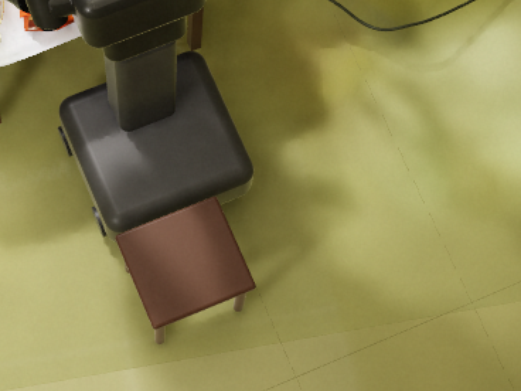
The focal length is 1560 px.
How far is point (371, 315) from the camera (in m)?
4.82
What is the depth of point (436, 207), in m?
4.94
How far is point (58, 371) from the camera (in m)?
4.70
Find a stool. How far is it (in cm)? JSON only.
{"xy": [176, 252], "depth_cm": 449.3}
